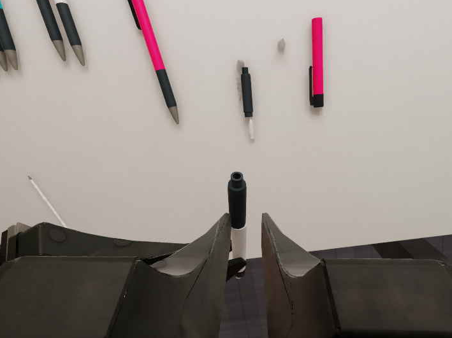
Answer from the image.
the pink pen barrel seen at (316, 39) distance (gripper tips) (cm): 19
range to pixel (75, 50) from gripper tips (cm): 25
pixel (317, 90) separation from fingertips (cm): 17
